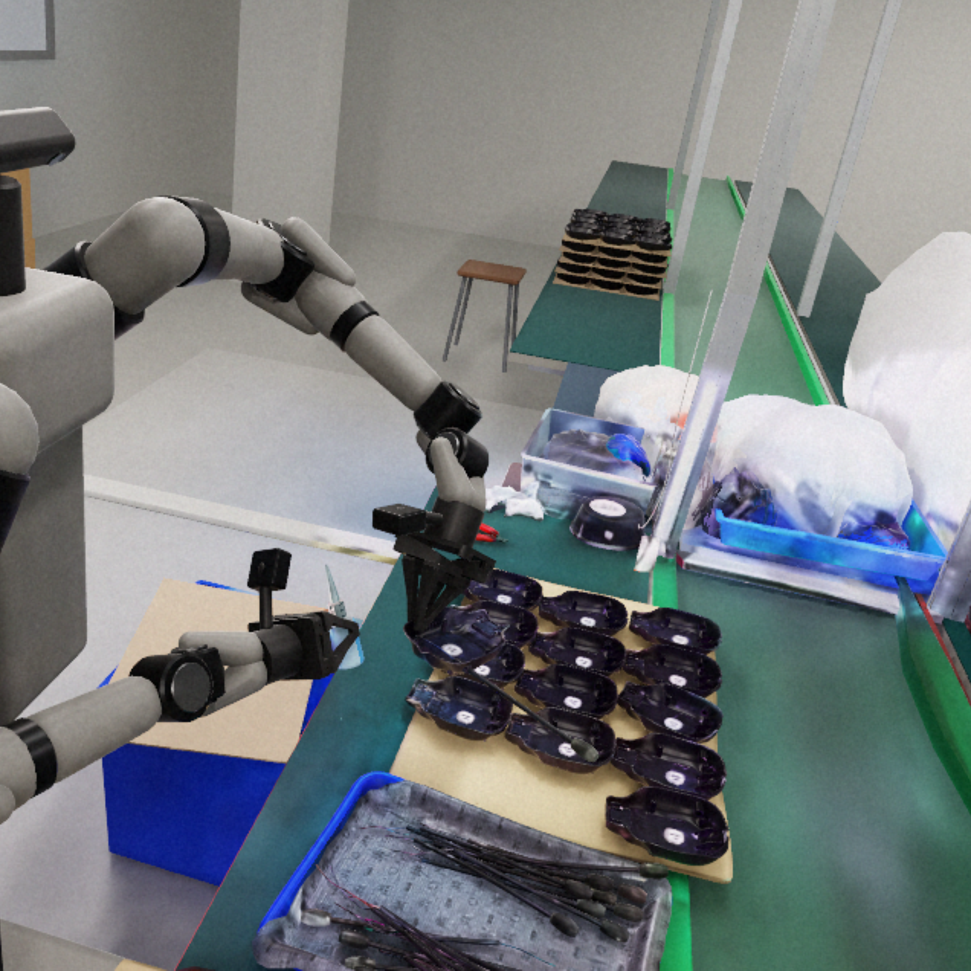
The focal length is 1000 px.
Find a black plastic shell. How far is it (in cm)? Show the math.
Location: (672, 819)
Opposite edges: (604, 806), (729, 841)
Span in pixels = √((729 − 604)² + (841 − 806)²) = 130 px
Physical span ≈ 12.9 cm
Distance = focal length × physical span / span in pixels = 1000 × 12.9 / 130 = 99.2 cm
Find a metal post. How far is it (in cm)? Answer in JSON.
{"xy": [809, 46], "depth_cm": 132.9}
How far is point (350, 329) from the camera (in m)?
1.181
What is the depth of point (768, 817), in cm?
116.2
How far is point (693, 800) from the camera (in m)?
1.087
